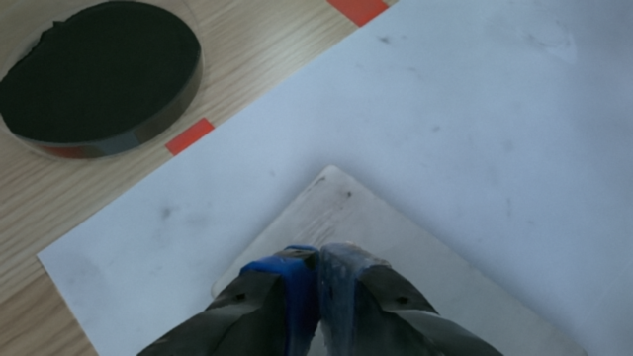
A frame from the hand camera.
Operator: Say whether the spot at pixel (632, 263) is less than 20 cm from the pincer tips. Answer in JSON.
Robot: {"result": true}
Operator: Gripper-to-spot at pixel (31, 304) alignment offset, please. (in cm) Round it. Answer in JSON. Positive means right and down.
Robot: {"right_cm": -10, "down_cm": 3}
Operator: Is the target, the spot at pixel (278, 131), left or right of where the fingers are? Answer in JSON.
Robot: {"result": "left"}
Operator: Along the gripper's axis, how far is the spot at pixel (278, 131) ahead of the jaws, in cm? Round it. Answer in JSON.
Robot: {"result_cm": 7}
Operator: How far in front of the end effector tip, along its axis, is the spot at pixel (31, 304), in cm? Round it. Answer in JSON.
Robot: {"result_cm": 2}
